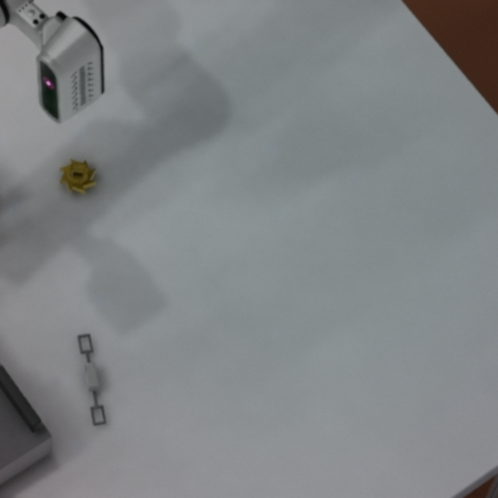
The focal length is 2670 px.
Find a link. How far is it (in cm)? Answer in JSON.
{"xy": [88, 368], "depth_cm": 208.0}
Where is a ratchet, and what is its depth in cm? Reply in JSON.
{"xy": [68, 180], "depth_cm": 215.1}
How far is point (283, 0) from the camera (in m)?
2.234
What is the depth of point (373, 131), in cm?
218.8
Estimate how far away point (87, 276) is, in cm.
212.6
